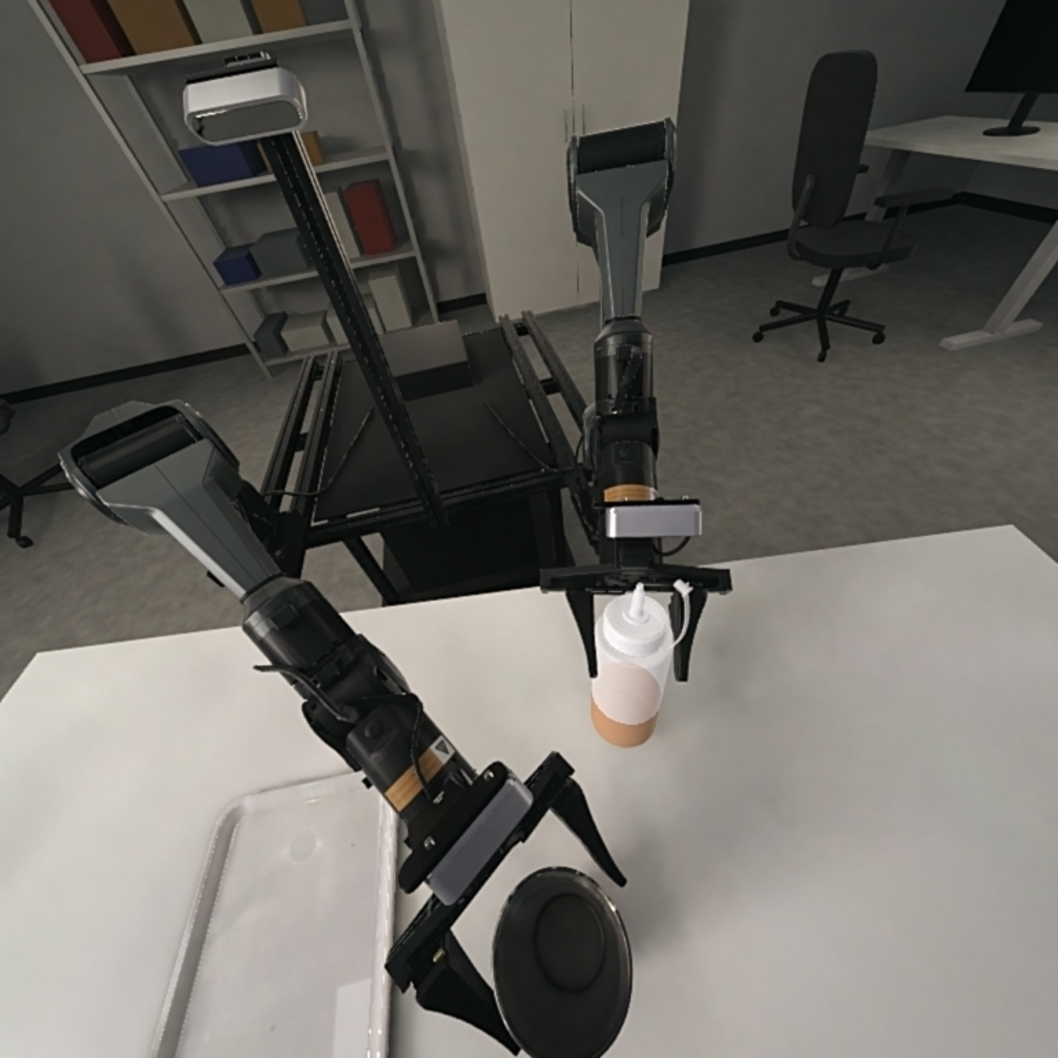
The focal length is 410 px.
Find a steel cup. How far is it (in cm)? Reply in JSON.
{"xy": [561, 985], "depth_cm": 33.1}
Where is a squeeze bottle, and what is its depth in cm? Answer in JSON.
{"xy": [613, 710], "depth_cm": 38.8}
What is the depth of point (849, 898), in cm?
34.5
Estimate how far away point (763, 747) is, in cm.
42.3
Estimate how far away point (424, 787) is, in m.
0.278
